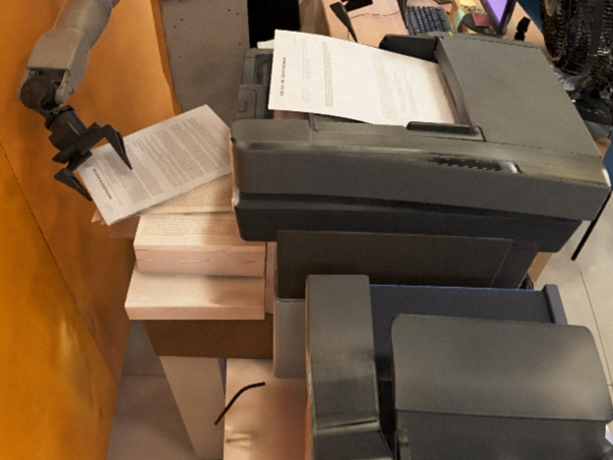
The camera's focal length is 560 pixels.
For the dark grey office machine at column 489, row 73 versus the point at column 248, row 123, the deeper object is the dark grey office machine at column 489, row 73.
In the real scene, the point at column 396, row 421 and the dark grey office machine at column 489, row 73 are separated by 21 in, point to point.
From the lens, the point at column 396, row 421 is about 21 in away.
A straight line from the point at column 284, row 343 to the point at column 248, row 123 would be 17 in long.
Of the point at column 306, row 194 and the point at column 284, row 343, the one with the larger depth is the point at column 284, row 343.
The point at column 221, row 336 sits 39 in from the camera.
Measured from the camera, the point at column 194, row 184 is 38 in away.
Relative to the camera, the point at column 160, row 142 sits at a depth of 41 in.
